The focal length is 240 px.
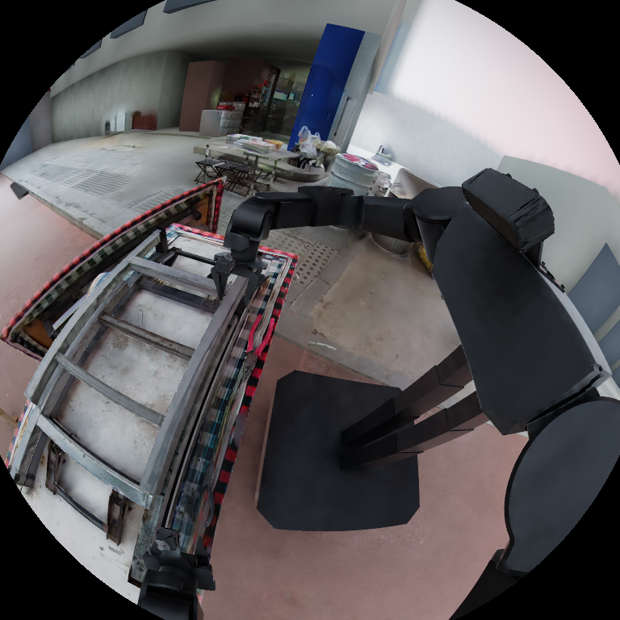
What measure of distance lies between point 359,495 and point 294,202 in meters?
0.911

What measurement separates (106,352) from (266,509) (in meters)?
0.642

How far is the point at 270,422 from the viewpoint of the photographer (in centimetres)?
74.5

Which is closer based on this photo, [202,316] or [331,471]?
[202,316]

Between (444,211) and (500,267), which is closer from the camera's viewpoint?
(500,267)

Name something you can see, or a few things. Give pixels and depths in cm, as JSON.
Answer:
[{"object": "red handled pliers", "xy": [249, 358], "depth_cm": 53.5}]

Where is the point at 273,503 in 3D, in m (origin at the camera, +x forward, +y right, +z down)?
(0.554, -0.114, 0.601)

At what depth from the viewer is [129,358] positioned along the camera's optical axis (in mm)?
449

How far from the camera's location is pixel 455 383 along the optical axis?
1.272ft

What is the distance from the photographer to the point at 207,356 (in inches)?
16.36

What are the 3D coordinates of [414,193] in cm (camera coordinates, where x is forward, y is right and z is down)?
(175.0, 91.5, -102.1)

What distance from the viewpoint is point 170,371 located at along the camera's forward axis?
18.38 inches

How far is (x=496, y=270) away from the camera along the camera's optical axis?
0.183 m

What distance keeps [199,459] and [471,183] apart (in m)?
0.578

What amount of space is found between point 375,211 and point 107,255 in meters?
0.947

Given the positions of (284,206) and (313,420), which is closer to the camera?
(284,206)

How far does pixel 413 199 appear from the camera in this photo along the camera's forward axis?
35.5cm

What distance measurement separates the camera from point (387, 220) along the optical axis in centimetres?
42.4
